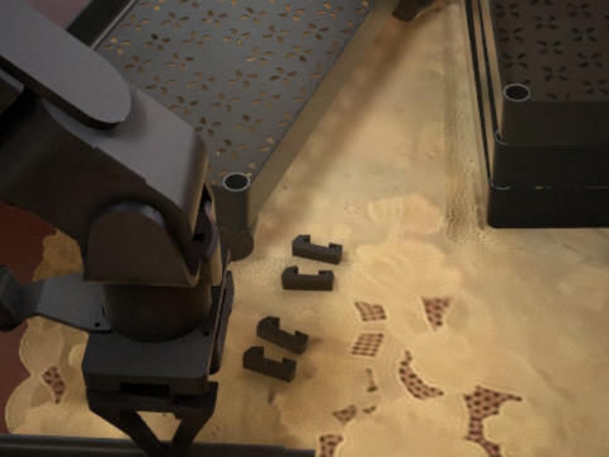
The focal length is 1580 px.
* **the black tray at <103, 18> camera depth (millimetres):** 1149
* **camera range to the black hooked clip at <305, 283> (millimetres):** 1002
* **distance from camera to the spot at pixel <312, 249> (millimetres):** 1021
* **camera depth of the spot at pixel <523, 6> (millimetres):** 1101
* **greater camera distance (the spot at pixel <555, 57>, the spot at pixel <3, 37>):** spot at pixel <555, 57>
